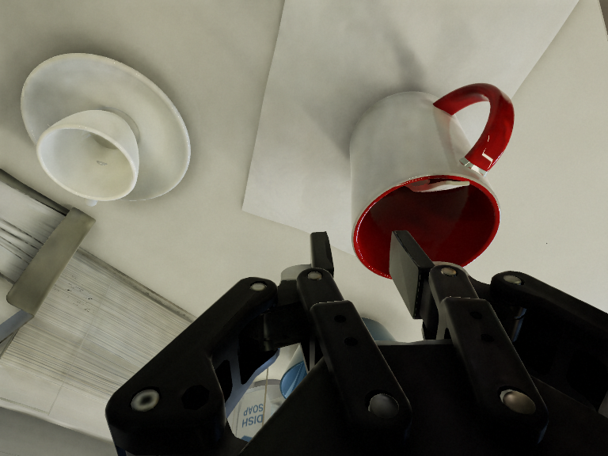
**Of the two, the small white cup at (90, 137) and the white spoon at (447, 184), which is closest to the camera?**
In the depth comparison of the small white cup at (90, 137) and the white spoon at (447, 184), the closer one is the white spoon.

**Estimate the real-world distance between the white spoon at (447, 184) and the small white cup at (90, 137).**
A straight line from the white spoon at (447, 184) to the small white cup at (90, 137) would be 10.4 in long.

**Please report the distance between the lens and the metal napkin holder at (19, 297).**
The metal napkin holder at (19, 297) is at a depth of 11.1 in.

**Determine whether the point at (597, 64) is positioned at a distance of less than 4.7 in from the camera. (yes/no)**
no

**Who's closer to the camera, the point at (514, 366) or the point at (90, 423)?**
Out of the point at (514, 366) and the point at (90, 423), closest to the camera is the point at (514, 366).

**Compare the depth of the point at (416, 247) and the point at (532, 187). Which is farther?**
Of the point at (416, 247) and the point at (532, 187), the more remote from the camera is the point at (532, 187).

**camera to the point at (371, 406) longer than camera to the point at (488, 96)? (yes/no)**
no

